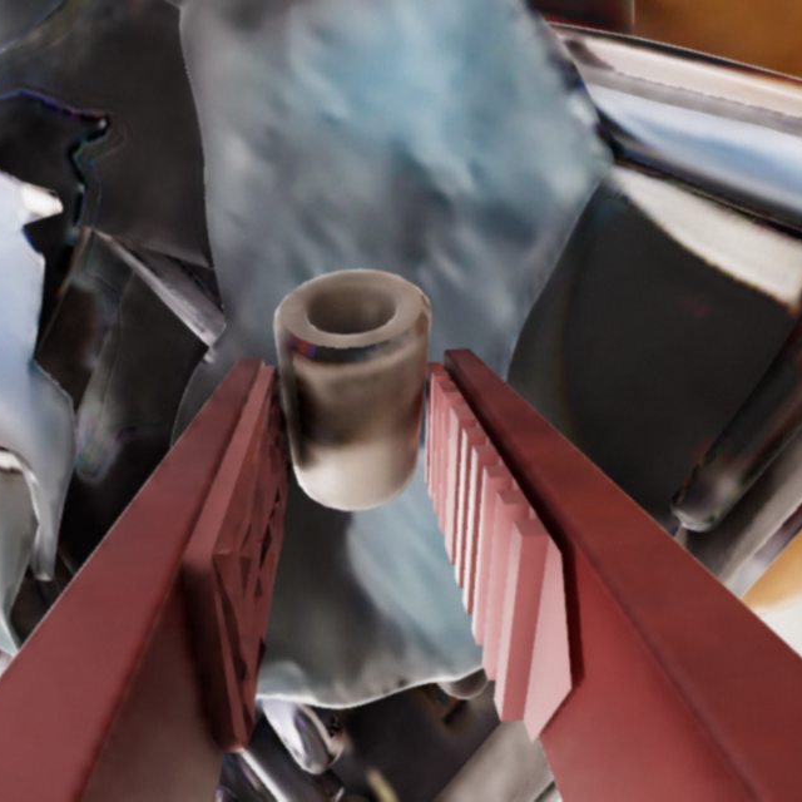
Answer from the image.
What depth does the camera see the socket @ 371,456 at (cm)? 7.4 centimeters
Planning a pinch grasp on the socket @ 371,456: how wide is it (cm)? 2.1 centimeters
Determine the length of the socket @ 371,456. Use cm. 3.8 centimeters
